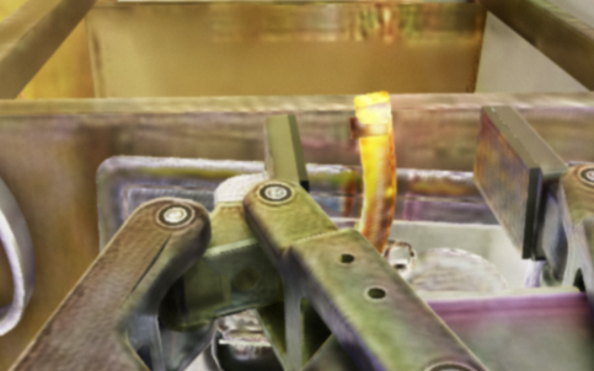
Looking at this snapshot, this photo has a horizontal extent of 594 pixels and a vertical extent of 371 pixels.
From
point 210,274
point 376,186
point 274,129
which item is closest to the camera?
point 210,274

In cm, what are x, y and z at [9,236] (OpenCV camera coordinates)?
(-9.9, 1.8, 23.0)

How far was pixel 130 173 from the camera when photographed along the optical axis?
21.0 centimetres

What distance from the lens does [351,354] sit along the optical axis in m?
0.088

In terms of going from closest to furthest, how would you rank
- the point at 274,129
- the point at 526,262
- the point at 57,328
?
the point at 57,328
the point at 274,129
the point at 526,262

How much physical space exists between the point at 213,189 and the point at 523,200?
0.335ft

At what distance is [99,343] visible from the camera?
0.294 feet

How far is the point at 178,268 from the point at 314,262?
1.00 inches

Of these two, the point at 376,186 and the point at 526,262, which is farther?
the point at 526,262

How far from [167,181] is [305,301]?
118 mm

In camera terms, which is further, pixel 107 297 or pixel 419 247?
pixel 419 247

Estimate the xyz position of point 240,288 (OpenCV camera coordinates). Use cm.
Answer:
(-1.1, 1.9, 12.6)

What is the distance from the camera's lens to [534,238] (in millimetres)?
145

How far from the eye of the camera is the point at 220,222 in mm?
127

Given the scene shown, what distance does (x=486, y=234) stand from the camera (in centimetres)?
25.4

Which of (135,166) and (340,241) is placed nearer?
(340,241)

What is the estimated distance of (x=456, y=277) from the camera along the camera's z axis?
0.241 meters

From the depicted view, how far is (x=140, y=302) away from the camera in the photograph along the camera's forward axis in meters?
0.099

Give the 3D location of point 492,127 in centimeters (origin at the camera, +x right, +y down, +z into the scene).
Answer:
(4.5, -1.3, 16.0)

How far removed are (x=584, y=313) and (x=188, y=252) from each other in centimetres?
6.1

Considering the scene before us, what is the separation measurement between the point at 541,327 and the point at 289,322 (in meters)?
0.038

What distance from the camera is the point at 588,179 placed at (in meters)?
0.128
